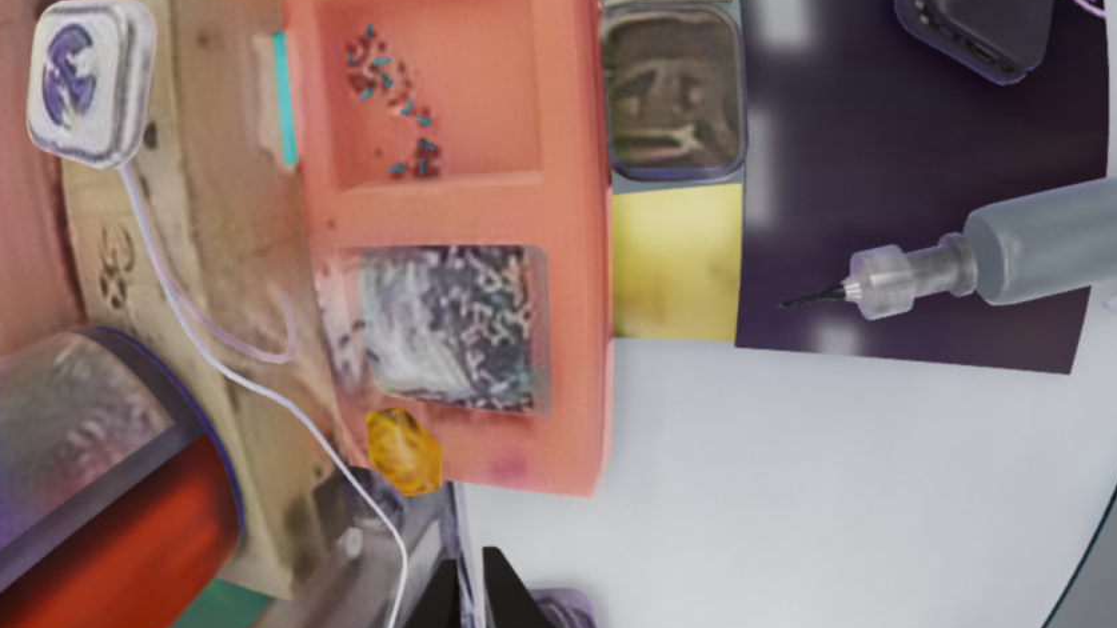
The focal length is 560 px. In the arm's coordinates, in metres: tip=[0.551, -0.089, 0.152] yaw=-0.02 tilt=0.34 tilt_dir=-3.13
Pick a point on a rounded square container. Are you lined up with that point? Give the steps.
Rounded square container: at (650, 115)
Going straight down, the gripper lands at: (543, 412)
Error right in the picture ~ 0.027 m
Error up in the picture ~ 0.088 m
Picture right, in the arm's axes = (cos(yaw), sin(yaw)) = (cos(-0.02), sin(-0.02)) = (1.000, -0.020)
Picture up, in the arm's axes = (-sin(yaw), cos(yaw)) = (0.020, 1.000)
Move = error right * picture right + error up * picture up = 0.027 * (1.000, -0.020) + 0.088 * (0.020, 1.000) = (0.029, 0.087) m
Goal = tip + move = (0.551, -0.089) + (0.029, 0.087) = (0.580, -0.002) m
Length of the move = sqrt(0.029**2 + 0.087**2) = 0.092 m
Lined up (within 0.02 m)? 0.092 >= 0.02, so no
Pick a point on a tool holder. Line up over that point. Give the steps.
Tool holder: at (91, 475)
Going straight down, the gripper lands at: (543, 412)
Error right in the picture ~ -0.085 m
Error up in the picture ~ 0.018 m (measured in the arm's xy plane; from this camera angle, the point appears below the landing spot)
Picture right, in the arm's axes = (cos(yaw), sin(yaw)) = (cos(-0.02), sin(-0.02)) = (1.000, -0.020)
Picture up, in the arm's axes = (-sin(yaw), cos(yaw)) = (0.020, 1.000)
Move = error right * picture right + error up * picture up = -0.085 * (1.000, -0.020) + 0.018 * (0.020, 1.000) = (-0.085, 0.020) m
Goal = tip + move = (0.551, -0.089) + (-0.085, 0.020) = (0.466, -0.069) m
Length of the move = sqrt((-0.085)**2 + 0.020**2) = 0.087 m
Lined up already (within 0.02 m)? 0.087 >= 0.02, so no
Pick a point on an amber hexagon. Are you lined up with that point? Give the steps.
Amber hexagon: at (402, 434)
Going straight down, the gripper lands at: (543, 412)
Error right in the picture ~ -0.040 m
Error up in the picture ~ -0.004 m
Picture right, in the arm's axes = (cos(yaw), sin(yaw)) = (cos(-0.02), sin(-0.02)) = (1.000, -0.020)
Picture up, in the arm's axes = (-sin(yaw), cos(yaw)) = (0.020, 1.000)
Move = error right * picture right + error up * picture up = -0.040 * (1.000, -0.020) + (-0.004) * (0.020, 1.000) = (-0.040, -0.003) m
Goal = tip + move = (0.551, -0.089) + (-0.040, -0.003) = (0.511, -0.092) m
Length of the move = sqrt((-0.040)**2 + (-0.003)**2) = 0.040 m
Lined up (within 0.02 m)? 0.040 >= 0.02, so no
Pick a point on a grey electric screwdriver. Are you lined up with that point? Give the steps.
Grey electric screwdriver: at (1005, 260)
Going straight down, the gripper lands at: (543, 412)
Error right in the picture ~ 0.125 m
Error up in the picture ~ 0.064 m
Picture right, in the arm's axes = (cos(yaw), sin(yaw)) = (cos(-0.02), sin(-0.02)) = (1.000, -0.020)
Picture up, in the arm's axes = (-sin(yaw), cos(yaw)) = (0.020, 1.000)
Move = error right * picture right + error up * picture up = 0.125 * (1.000, -0.020) + 0.064 * (0.020, 1.000) = (0.126, 0.061) m
Goal = tip + move = (0.551, -0.089) + (0.126, 0.061) = (0.677, -0.028) m
Length of the move = sqrt(0.126**2 + 0.061**2) = 0.140 m
Lined up (within 0.02 m)? 0.140 >= 0.02, so no
